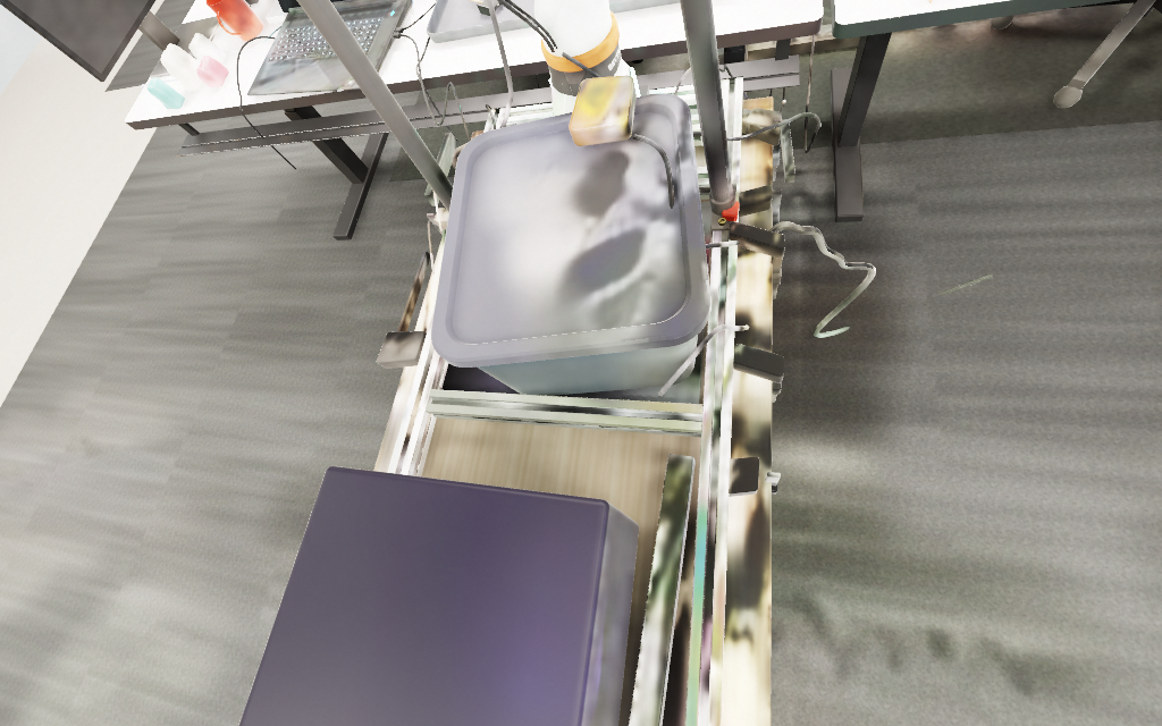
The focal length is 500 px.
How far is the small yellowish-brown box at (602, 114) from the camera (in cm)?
69.2
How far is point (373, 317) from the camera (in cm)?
183.5
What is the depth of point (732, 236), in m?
0.761
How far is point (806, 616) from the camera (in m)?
1.152
